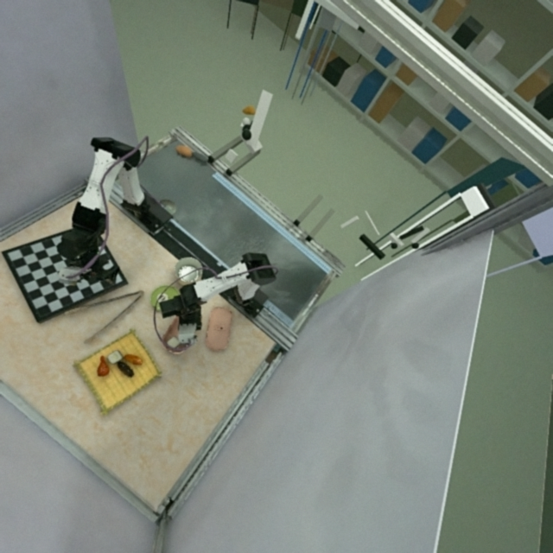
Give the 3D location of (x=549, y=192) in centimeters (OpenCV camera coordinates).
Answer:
(50.9, -15.7, 48.2)

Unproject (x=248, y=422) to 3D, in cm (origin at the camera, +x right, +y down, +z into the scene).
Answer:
(-10.4, 54.0, 95.5)

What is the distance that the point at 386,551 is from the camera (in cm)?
26.9

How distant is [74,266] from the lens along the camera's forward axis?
2.732 ft

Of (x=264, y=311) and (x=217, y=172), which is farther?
(x=217, y=172)

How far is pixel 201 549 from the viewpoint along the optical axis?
583 millimetres

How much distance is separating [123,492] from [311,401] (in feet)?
2.507

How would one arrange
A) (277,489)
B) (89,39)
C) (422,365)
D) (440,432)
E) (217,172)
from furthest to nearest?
(217,172), (89,39), (277,489), (422,365), (440,432)

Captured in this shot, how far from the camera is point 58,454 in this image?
2.685 feet

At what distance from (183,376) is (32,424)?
0.481 m

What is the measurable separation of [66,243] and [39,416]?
61.3 centimetres

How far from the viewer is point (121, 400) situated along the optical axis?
92.9 cm

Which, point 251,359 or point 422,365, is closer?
point 422,365

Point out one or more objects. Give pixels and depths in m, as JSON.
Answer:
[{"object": "yellow bamboo mat", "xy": [111, 386], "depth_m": 0.941}, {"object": "pink lunch box lid", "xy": [212, 342], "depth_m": 1.103}]

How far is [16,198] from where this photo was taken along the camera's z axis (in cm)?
100.8

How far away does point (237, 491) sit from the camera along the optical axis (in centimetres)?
63.8

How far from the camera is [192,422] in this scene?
983 millimetres

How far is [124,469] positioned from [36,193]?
1.118 m
